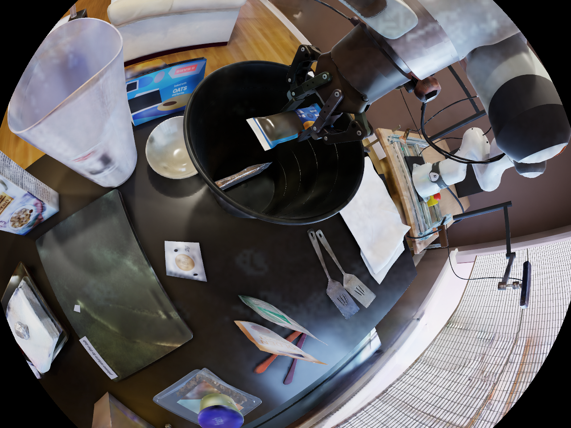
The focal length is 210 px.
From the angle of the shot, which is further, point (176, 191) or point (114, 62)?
point (176, 191)

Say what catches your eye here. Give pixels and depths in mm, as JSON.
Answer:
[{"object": "small blue packet", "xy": [290, 129], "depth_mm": 255}, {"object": "large white cloth", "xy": [376, 226], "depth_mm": 651}, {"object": "dark flat rectangular slab", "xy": [82, 274], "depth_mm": 281}, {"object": "tall white container", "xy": [101, 150], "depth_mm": 212}, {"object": "metal spatula", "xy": [367, 299], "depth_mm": 543}]

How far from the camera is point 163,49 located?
43.46 inches

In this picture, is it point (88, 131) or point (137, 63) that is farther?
point (137, 63)

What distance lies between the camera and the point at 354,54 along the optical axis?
0.13m

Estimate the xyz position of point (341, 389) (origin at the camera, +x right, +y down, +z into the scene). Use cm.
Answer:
(32.2, 101.0, 84.7)

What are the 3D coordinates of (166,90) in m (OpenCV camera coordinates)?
(-0.291, -0.302, 0.380)

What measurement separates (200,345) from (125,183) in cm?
42.4

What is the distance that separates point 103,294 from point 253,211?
16.11 inches

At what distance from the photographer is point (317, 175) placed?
15.64 inches

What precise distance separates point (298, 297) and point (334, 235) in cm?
20.9

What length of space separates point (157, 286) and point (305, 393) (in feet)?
2.94

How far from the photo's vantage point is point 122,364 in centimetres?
27.0

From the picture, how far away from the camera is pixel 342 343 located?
1.737 ft

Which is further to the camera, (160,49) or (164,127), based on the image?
(160,49)

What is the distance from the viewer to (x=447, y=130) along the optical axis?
92.7cm

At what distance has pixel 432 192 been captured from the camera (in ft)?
2.42

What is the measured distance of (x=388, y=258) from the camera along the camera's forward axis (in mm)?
608
